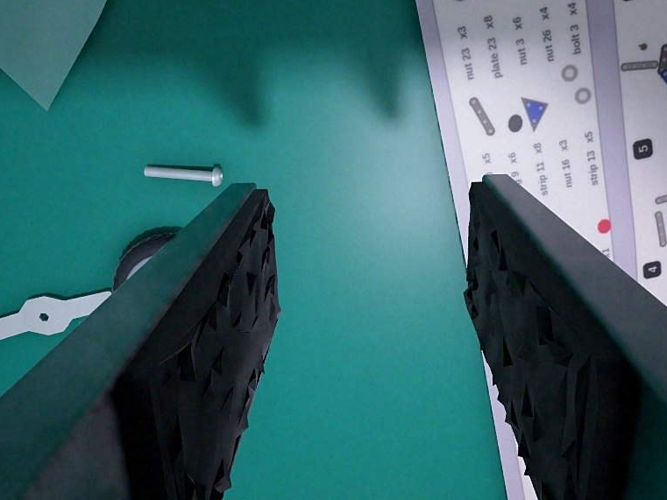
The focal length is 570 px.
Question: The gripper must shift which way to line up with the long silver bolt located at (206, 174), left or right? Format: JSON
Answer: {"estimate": "left"}

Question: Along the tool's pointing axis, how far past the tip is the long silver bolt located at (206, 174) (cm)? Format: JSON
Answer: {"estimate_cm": 7.3}

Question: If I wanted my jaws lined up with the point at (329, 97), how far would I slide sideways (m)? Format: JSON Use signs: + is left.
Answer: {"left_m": 0.011}

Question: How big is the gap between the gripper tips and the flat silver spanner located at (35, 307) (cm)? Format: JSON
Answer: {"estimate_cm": 13.8}

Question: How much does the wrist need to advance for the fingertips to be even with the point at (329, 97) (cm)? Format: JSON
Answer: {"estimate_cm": 7.8}

